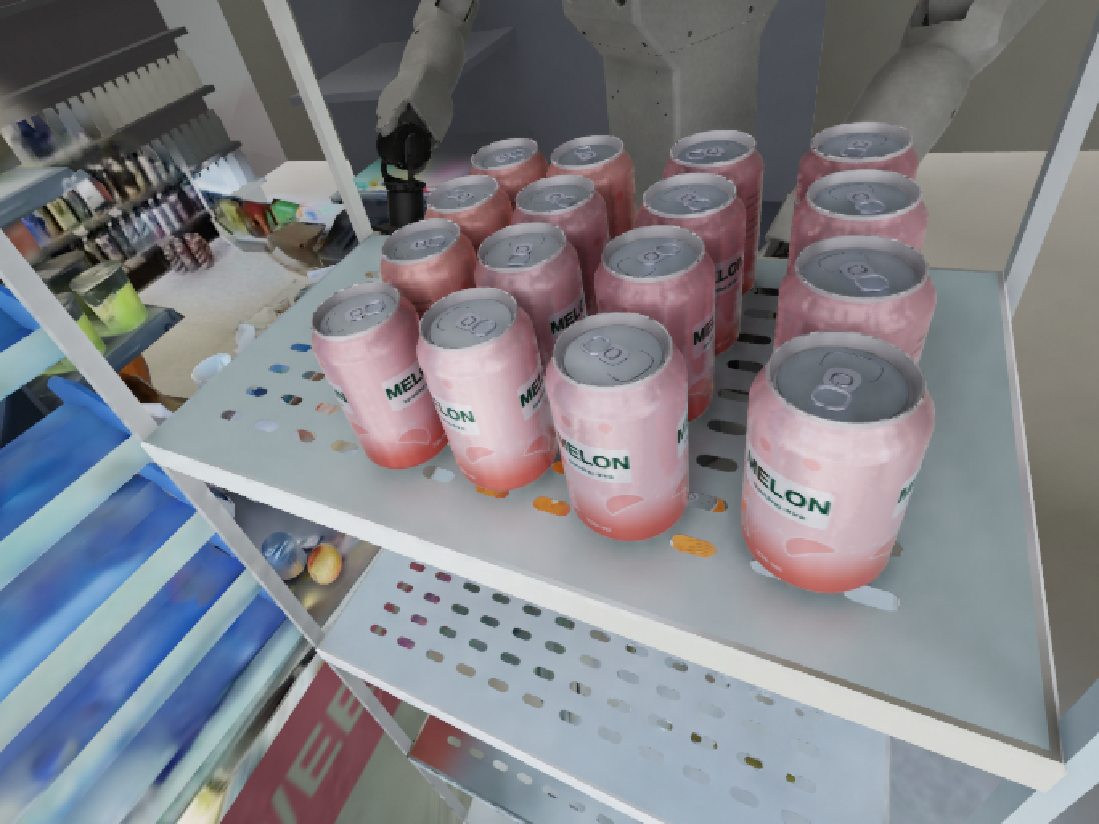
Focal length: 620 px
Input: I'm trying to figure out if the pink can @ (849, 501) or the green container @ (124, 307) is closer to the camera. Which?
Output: the pink can
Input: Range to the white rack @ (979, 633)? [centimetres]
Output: roughly 26.0 centimeters
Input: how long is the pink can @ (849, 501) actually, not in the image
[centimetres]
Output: roughly 11.7 centimeters
